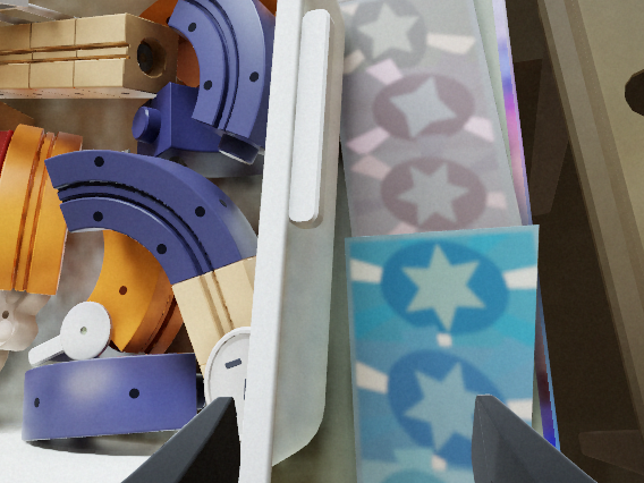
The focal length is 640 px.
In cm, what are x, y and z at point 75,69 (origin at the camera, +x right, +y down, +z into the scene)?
(-11.9, -8.3, 30.9)

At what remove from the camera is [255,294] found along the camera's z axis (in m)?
0.20

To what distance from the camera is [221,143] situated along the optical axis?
0.883 feet

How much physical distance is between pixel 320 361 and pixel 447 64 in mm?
156

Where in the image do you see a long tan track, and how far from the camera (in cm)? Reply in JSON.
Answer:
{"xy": [5, 66], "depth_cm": 33.9}

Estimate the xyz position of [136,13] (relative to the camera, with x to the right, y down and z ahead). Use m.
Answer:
(-0.106, -0.130, 0.365)

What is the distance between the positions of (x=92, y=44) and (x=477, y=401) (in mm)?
266

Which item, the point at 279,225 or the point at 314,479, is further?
the point at 314,479

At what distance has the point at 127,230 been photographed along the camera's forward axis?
0.879ft

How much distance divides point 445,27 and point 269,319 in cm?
19.4

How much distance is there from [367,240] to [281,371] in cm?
9.7

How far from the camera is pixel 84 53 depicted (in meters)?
0.31

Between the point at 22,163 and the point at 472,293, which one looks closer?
the point at 472,293

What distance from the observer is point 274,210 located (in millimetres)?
203

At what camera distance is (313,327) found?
0.27m

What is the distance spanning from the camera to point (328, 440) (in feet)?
0.96

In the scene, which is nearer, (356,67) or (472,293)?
(472,293)

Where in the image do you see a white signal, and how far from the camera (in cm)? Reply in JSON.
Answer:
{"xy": [92, 320], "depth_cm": 29.8}

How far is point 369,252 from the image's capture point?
30.2 centimetres
